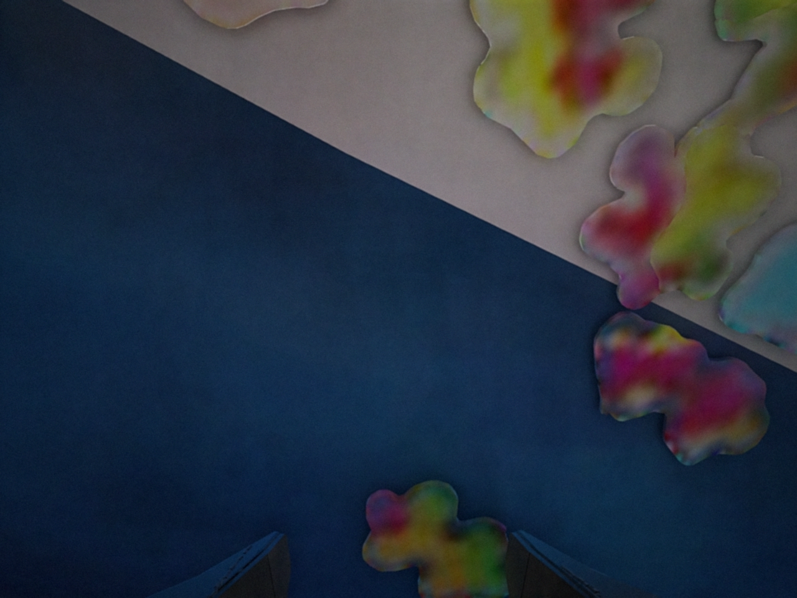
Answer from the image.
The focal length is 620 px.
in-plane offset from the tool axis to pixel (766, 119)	2.4 inches right, then 3.1 inches up
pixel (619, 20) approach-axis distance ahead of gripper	0.8 inches
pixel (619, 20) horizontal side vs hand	right
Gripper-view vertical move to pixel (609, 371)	up
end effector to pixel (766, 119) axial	0.7 inches
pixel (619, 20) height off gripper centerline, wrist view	3.7 inches up
